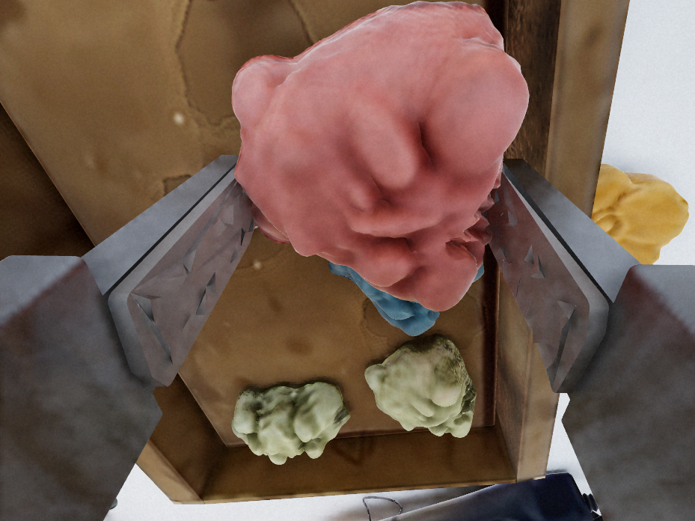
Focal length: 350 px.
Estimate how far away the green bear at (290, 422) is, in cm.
16.2
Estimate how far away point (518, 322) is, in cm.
13.1
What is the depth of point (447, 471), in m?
0.173
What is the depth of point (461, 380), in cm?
14.9
